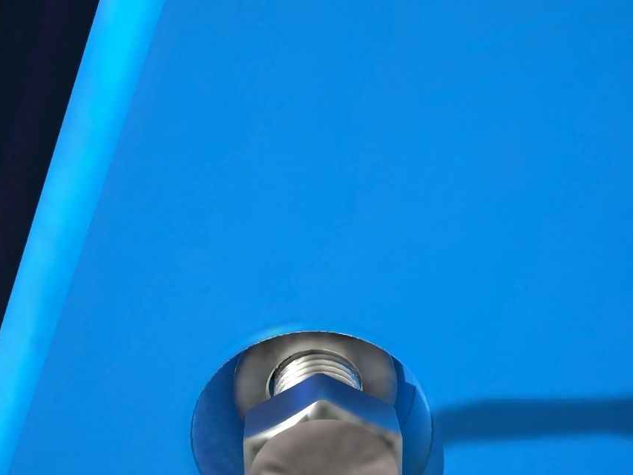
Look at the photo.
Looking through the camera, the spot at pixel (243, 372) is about 12.7 centimeters away.
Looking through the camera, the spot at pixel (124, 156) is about 10.0 centimeters away.
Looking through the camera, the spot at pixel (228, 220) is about 10.4 centimeters away.
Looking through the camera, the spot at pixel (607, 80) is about 9.9 centimeters away.
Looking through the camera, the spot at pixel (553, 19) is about 9.6 centimeters away.
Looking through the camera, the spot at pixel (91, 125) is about 10.2 centimeters away.
